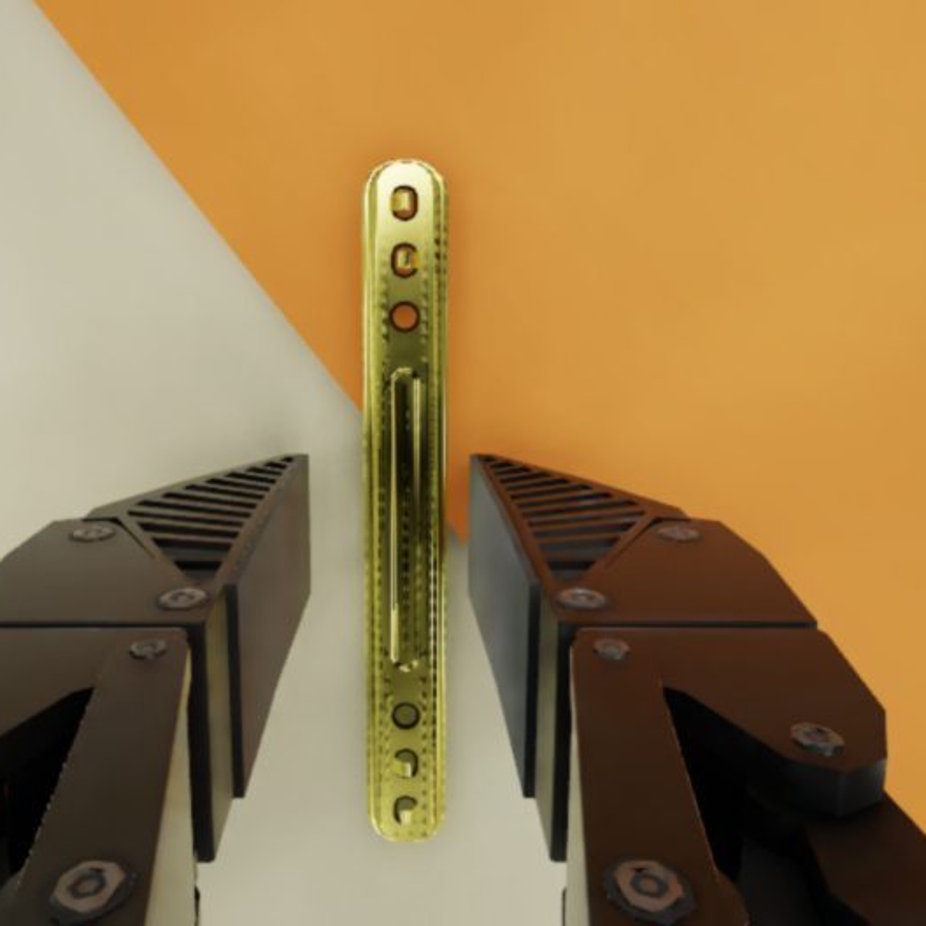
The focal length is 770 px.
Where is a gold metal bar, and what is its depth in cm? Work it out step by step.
Location: (400, 655)
Opposite edges: (405, 160), (405, 841)
Span in the image = 841 - 160 = 681 px
Physical span ≈ 13.6 cm
Distance = focal length × physical span / span in the image = 770 × 13.6 / 681 = 15.4 cm
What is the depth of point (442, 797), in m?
0.16
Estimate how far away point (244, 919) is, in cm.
16.7
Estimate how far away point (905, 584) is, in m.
0.16
